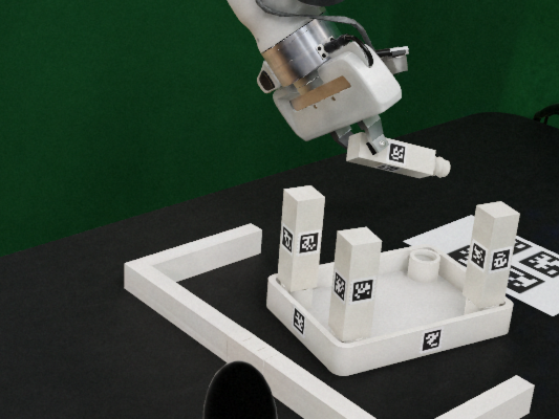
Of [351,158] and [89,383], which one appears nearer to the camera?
[89,383]

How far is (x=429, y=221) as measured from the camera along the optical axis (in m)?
1.291

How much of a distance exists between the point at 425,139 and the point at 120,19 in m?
0.813

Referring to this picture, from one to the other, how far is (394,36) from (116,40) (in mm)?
592

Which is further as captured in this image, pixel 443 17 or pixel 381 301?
pixel 443 17

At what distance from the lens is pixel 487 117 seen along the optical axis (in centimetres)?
165.4

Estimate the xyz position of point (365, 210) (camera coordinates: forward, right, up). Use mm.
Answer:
(1309, 107, -1)

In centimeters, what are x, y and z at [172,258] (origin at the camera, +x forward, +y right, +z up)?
(109.7, -11.2, -5.1)

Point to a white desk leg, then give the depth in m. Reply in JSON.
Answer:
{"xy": [363, 242], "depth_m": 0.931}

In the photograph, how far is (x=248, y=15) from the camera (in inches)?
45.34

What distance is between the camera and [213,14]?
2140 mm

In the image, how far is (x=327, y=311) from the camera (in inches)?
41.83

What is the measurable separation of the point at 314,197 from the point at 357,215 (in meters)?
0.289

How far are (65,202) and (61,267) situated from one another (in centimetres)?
111.2

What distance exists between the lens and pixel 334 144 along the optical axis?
92.18 inches

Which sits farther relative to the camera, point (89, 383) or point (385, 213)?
point (385, 213)

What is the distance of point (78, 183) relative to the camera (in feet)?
7.239

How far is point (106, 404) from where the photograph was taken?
0.908 meters
